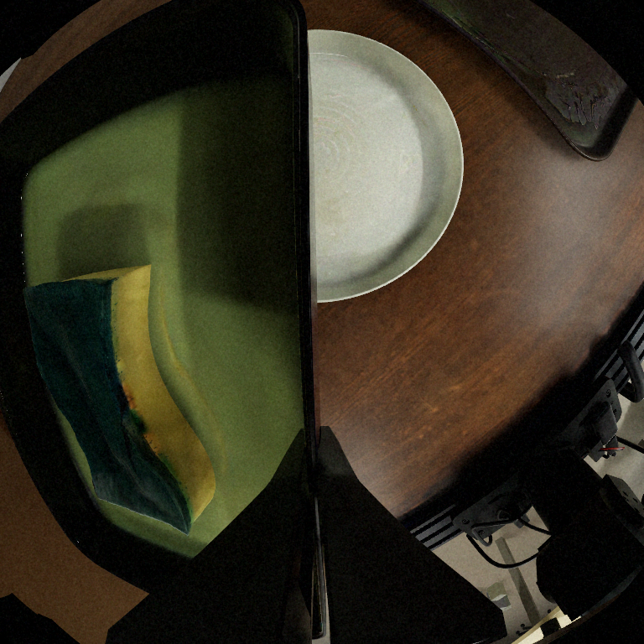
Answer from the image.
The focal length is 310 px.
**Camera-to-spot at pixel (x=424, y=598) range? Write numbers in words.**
twenty-six millimetres

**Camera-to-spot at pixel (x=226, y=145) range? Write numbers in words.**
eighty-five millimetres

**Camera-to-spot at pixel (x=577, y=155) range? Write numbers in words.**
one hundred seventy-nine millimetres

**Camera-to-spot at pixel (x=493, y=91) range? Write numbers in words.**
one hundred seventy-two millimetres

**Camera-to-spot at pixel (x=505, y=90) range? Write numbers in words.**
one hundred seventy-one millimetres

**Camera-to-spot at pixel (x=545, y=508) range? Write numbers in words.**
one hundred seventy millimetres

